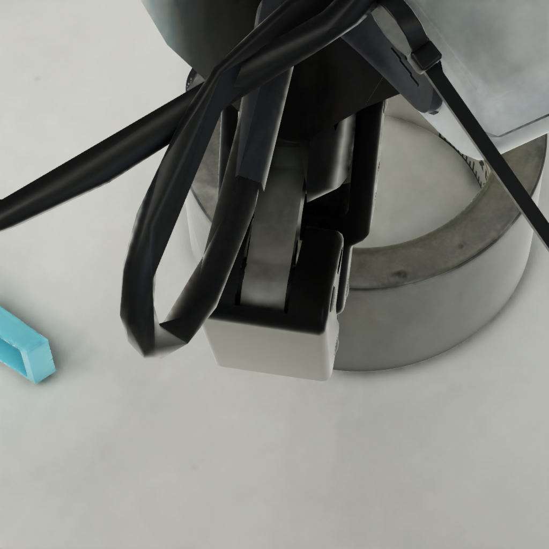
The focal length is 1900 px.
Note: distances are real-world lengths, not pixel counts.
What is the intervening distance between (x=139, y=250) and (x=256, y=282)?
109 millimetres

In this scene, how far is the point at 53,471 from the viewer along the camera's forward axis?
0.53 meters

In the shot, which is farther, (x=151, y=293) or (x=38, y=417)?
(x=38, y=417)

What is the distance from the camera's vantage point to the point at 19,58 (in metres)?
0.60

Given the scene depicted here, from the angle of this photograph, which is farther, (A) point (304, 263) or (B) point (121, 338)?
(B) point (121, 338)

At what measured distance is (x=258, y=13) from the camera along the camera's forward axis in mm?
333

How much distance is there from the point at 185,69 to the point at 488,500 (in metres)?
0.17

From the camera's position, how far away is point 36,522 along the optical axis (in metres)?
0.52

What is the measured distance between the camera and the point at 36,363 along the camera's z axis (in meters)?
0.53

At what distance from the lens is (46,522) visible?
20.57 inches

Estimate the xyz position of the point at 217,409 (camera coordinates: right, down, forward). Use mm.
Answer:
(-16, 38, 538)

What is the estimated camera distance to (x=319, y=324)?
1.248ft

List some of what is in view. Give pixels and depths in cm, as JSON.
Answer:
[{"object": "blue clamp peg", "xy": [29, 349], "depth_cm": 52.4}]

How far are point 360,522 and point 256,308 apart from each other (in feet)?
0.51

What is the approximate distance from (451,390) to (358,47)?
0.807ft

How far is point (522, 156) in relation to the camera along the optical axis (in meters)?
0.52

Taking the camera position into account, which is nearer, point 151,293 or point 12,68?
point 151,293

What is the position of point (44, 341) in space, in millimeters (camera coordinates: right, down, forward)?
(-64, 19, 525)
